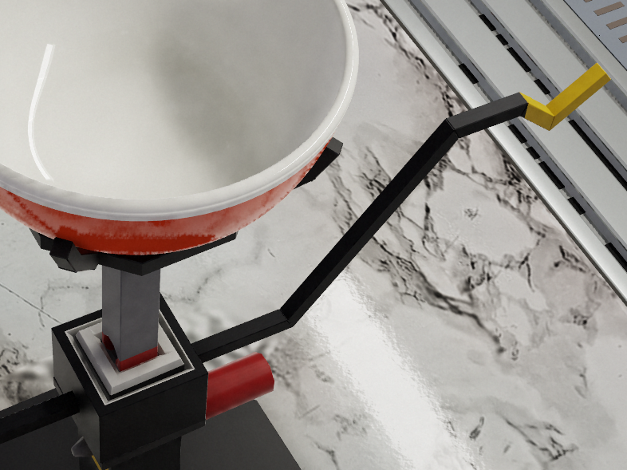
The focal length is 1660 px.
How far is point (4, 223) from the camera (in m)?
0.760
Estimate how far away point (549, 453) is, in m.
0.709
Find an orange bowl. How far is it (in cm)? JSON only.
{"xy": [53, 16], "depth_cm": 48.6}
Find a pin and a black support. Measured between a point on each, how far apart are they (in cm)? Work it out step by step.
Pin: pixel (225, 381), depth ~ 60.7 cm
Black support: pixel (155, 419), depth ~ 56.2 cm
Offset across the image ~ 2.2 cm
Depth offset = 60.7 - 56.2 = 4.5 cm
Distance = sqrt(offset across the image**2 + depth offset**2) = sqrt(2.2**2 + 4.5**2) = 5.0 cm
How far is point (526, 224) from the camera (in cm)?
79.1
